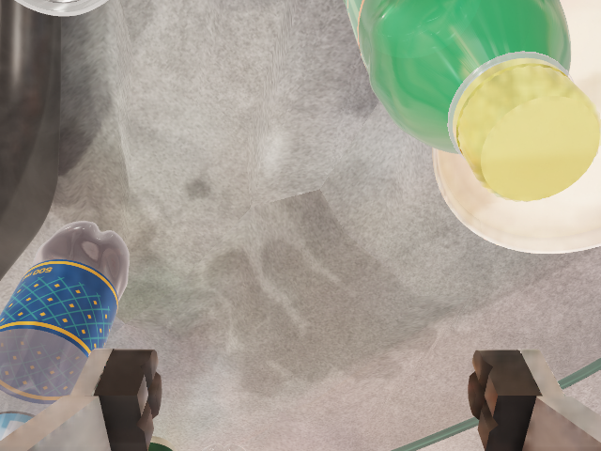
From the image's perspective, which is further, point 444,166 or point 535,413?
point 444,166

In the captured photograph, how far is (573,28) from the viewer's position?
1.130ft

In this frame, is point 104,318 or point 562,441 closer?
point 562,441

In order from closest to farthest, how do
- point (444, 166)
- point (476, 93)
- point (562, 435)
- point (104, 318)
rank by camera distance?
point (562, 435)
point (476, 93)
point (104, 318)
point (444, 166)

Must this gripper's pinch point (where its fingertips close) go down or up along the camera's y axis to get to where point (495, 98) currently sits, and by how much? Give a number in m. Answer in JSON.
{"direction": "up", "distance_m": 0.064}

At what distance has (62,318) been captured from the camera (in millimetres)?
332

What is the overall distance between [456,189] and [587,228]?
0.344 ft

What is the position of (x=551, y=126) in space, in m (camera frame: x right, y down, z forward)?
(0.057, -0.022, 0.131)

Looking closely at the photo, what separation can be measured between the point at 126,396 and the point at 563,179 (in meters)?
0.11

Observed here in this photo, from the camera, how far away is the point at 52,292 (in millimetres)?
344

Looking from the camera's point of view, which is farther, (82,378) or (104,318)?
(104,318)

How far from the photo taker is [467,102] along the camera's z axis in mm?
143

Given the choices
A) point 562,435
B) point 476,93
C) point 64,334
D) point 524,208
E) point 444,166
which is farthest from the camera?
point 524,208

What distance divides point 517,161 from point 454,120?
0.85 inches

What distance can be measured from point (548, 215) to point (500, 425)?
0.33m

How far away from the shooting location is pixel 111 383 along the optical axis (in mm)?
126

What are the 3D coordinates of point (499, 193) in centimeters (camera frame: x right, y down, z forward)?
(4.8, -0.8, 14.1)

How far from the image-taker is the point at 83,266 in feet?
1.22

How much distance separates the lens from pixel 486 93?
0.14 metres

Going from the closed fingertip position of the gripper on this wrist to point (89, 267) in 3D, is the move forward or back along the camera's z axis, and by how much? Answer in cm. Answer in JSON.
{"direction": "forward", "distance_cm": 22.9}

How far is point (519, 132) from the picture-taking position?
0.13 meters

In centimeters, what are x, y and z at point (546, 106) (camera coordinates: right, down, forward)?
(5.4, -2.6, 12.8)

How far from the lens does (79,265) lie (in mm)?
369

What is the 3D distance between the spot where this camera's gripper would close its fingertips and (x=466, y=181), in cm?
28.7

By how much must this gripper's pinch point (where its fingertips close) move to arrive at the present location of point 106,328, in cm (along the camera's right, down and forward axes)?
(-12.6, 3.0, 22.0)

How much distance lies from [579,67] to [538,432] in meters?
0.30
